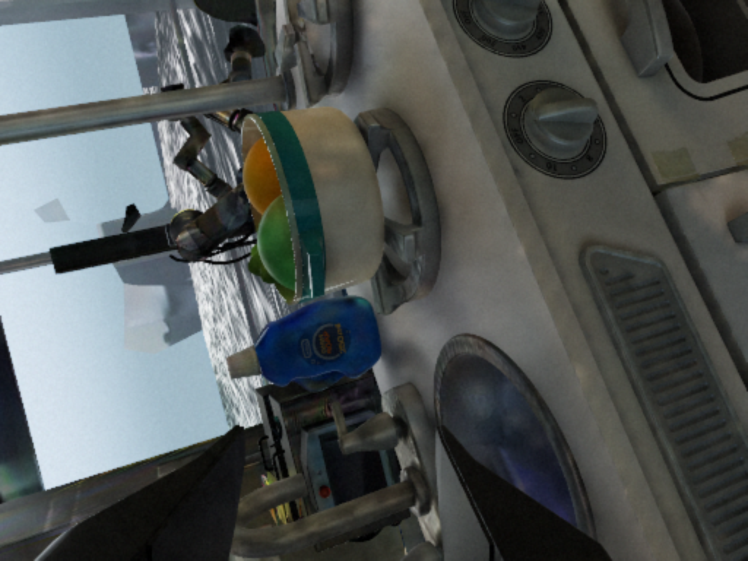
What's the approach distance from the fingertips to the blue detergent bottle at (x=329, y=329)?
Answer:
About 312 mm.
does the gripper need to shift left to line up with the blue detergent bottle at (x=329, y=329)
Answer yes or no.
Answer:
yes
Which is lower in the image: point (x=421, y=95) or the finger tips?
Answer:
The finger tips are lower in the image.
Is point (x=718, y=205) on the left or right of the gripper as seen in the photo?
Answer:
It's right for point (x=718, y=205).
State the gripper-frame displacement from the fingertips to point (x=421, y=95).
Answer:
Head 37 mm to the right, 138 mm up and 172 mm forward.
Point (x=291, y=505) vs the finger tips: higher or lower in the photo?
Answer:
Point (x=291, y=505) is lower in the photo.
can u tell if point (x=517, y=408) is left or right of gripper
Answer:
Right, judging by the image.
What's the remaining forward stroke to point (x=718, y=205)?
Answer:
Around 146 mm to go.
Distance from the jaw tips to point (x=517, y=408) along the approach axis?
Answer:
232 mm forward.
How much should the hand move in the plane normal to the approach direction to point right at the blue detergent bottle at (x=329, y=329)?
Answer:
The sideways and vertical offset from the gripper's axis to the blue detergent bottle at (x=329, y=329) is 26 mm to the left and 21 mm down.
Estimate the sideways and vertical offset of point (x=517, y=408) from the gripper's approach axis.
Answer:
The sideways and vertical offset from the gripper's axis to point (x=517, y=408) is 110 mm to the right and 61 mm down.
